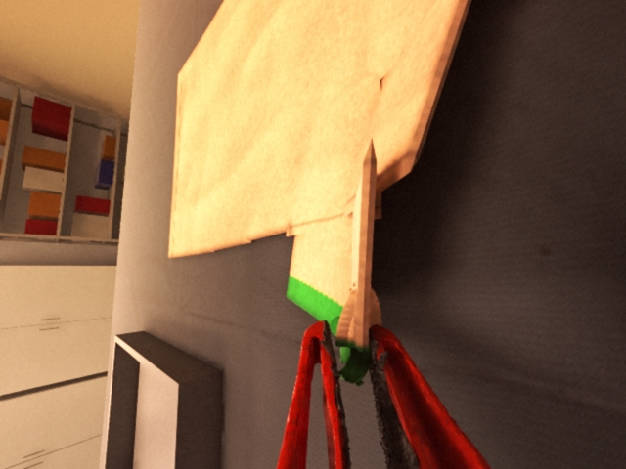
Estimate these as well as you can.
Query: Which is at less depth: the spot at pixel (x=593, y=310) or the spot at pixel (x=324, y=431)?
[A] the spot at pixel (x=593, y=310)
[B] the spot at pixel (x=324, y=431)
Result: A
Query: Not the pixel distance, the real one: how far is the spot at pixel (x=593, y=310) from the spot at pixel (x=519, y=447)? Answer in inches. Round it.
Result: 2 inches
Query: Say the depth of the spot at pixel (x=519, y=447). Answer in inches. Round it.
Result: 4 inches
Query: What's the distance to the spot at pixel (x=491, y=404) from the camera position?
[A] 4 inches
[B] 8 inches
[C] 16 inches
Result: A
Query: For this image, determine the depth of the spot at pixel (x=593, y=125).
[A] 7 inches
[B] 1 inch
[C] 2 inches
[D] 3 inches
Result: D
Query: What depth does the camera see the spot at pixel (x=589, y=214) at?
[A] 3 inches
[B] 2 inches
Result: A
Query: In this picture, how far from the camera is the spot at pixel (x=554, y=317)?
[A] 6 inches
[B] 12 inches
[C] 4 inches
[D] 21 inches
Result: C
